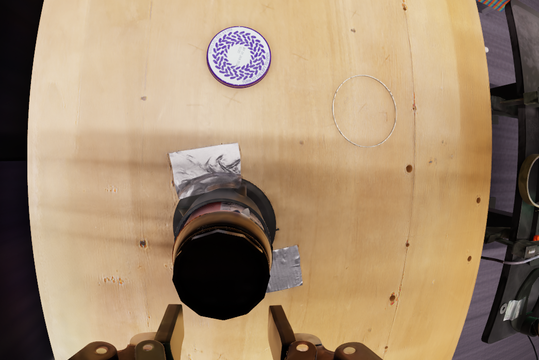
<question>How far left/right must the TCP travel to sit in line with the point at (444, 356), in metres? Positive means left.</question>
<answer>-0.330</answer>
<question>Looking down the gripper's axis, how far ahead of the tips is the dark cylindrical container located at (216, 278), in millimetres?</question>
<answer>32</answer>
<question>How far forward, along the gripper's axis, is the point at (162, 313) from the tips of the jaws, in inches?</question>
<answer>6.2</answer>
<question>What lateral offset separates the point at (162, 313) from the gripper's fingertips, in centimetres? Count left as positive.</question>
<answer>7.4</answer>
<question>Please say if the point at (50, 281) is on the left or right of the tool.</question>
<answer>left</answer>
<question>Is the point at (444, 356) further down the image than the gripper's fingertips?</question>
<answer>yes</answer>
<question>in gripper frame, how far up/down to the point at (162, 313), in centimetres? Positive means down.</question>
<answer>9.3</answer>
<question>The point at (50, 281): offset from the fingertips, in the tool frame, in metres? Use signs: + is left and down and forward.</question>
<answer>0.218, 0.068, 0.159</answer>
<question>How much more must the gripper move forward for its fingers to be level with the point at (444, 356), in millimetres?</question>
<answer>156</answer>
